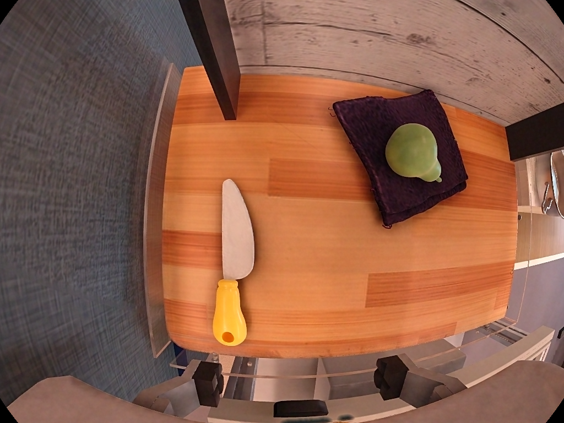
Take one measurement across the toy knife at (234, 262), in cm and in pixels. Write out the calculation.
Physical size ≈ 2.3 cm
Edge pixels: (222, 261), (253, 264)
Size in pixels = √((253 - 222)² + (264 - 261)²) = 31 px
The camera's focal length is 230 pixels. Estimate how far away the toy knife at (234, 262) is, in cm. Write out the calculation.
Depth = focal length × physical size / size in pixels = 230 × 2.3 / 31 = 17.1 cm
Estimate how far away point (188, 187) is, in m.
0.177
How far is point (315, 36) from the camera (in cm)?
12.8
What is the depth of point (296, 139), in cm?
17.9
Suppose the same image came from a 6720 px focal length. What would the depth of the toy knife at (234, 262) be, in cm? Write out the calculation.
Depth = focal length × physical size / size in pixels = 6720 × 2.3 / 31 = 498.6 cm
